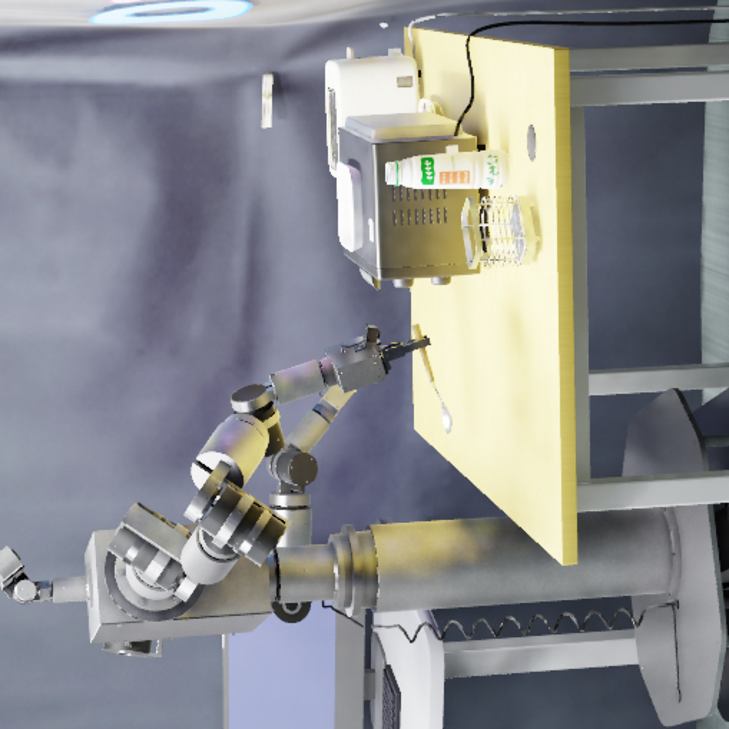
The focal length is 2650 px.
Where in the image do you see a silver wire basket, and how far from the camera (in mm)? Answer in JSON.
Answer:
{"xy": [522, 216], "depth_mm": 4173}

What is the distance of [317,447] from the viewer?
5.73m

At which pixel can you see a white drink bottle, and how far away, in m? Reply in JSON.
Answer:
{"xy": [493, 166], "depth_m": 4.276}

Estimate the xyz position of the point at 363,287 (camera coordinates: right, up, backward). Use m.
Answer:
(-0.003, 0.166, -5.689)

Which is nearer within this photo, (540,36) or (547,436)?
(547,436)

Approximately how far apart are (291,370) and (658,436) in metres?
0.94

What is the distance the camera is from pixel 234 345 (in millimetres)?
5664

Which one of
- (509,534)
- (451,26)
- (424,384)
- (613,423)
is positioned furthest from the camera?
(613,423)

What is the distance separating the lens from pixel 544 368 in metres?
4.12

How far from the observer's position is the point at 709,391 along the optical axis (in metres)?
5.83

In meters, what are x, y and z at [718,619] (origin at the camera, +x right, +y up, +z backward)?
(0.610, -0.440, -4.590)

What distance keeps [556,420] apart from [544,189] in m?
0.35

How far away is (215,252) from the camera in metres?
5.60

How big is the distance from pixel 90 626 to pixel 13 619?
916 millimetres

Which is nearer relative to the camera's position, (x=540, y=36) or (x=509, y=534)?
(x=509, y=534)

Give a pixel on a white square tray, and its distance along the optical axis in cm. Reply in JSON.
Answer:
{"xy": [345, 228], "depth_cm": 465.1}

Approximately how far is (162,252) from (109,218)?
13.7 centimetres

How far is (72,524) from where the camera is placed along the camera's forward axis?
18.589 feet

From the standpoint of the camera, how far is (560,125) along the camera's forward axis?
3.98 metres

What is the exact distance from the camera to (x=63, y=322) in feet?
18.32
